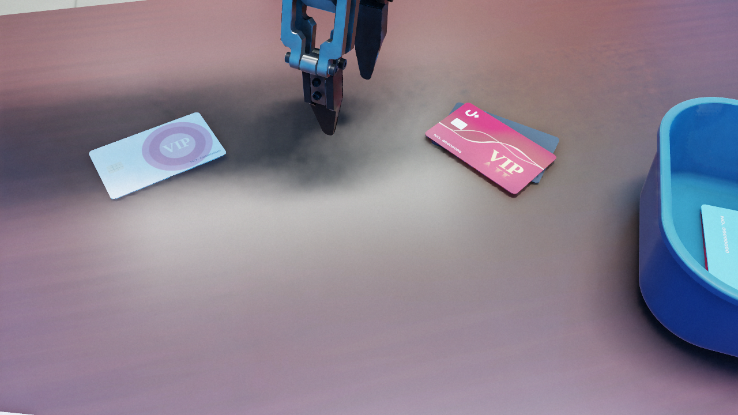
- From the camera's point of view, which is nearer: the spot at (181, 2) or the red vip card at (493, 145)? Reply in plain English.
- Of the spot at (181, 2) and the red vip card at (493, 145), the lower depth value goes to the red vip card at (493, 145).
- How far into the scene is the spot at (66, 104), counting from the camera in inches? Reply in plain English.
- The estimated depth of the spot at (66, 104) from the camera is 18.8 inches.
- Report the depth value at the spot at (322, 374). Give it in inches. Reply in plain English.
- From the lens, the spot at (322, 374) is about 13.5 inches away.
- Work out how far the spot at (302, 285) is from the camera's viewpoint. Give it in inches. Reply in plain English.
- Relative to the camera, the spot at (302, 285) sits at a depth of 14.9 inches.
